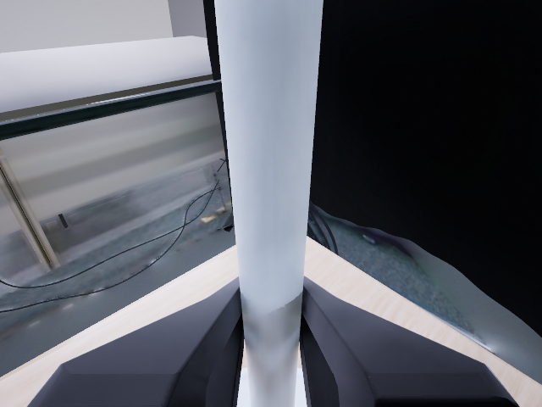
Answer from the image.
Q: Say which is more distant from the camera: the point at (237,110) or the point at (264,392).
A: The point at (264,392)
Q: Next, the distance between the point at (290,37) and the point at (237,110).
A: 16 millimeters
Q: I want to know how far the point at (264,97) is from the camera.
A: 57 millimeters
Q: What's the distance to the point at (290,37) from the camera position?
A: 52 millimeters
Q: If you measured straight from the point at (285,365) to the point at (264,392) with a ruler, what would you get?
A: 18 millimeters
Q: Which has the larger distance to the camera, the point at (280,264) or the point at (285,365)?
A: The point at (285,365)
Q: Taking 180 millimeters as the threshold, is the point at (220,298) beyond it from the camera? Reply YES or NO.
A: NO
